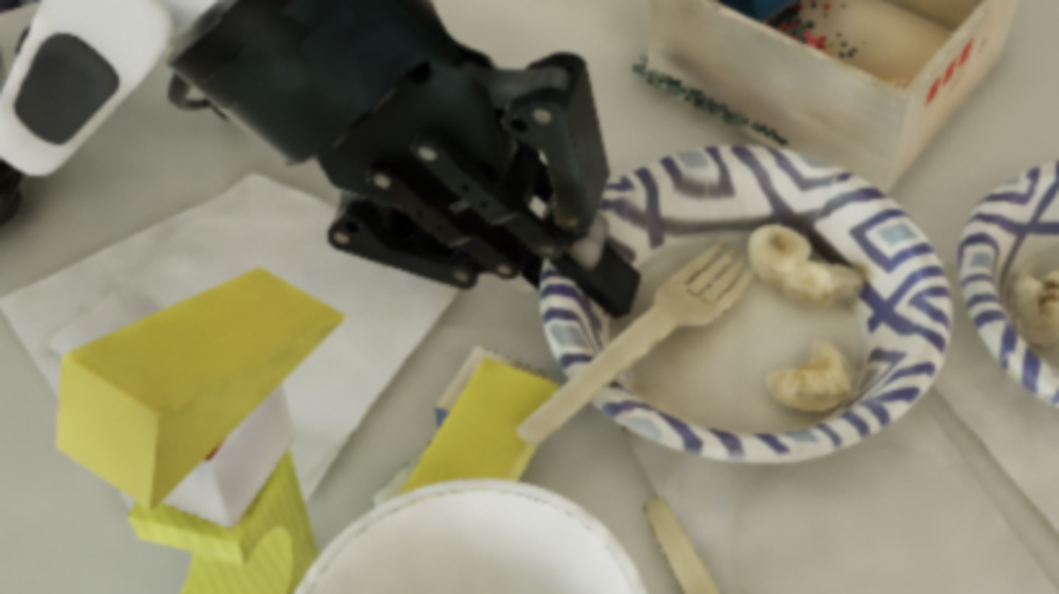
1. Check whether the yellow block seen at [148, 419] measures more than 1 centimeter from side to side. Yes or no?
yes
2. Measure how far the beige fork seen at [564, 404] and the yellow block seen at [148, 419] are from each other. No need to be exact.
around 17 centimeters
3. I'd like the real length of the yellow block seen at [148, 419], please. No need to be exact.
around 6 centimeters
